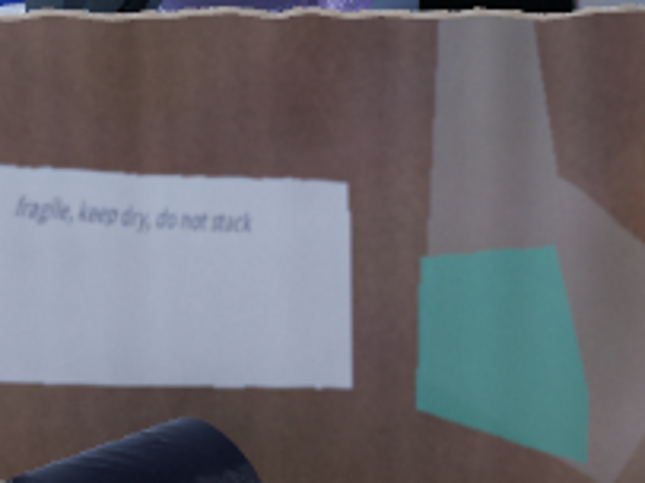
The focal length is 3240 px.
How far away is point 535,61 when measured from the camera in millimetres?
552

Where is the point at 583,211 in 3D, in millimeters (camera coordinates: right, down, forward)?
(44, -5, 558)

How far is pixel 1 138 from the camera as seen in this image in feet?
1.870

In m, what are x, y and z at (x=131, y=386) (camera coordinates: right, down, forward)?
(-0.034, 0.026, 0.581)

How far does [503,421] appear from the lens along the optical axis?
0.572 m

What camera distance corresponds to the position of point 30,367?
582 millimetres

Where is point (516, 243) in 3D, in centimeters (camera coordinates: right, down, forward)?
(3.3, 0.0, 56.2)

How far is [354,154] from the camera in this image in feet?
1.841

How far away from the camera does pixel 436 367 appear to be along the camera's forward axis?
0.571 m

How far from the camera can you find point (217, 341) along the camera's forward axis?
576 mm

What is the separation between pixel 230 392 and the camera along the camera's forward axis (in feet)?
1.897

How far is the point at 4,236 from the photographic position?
57.6 cm
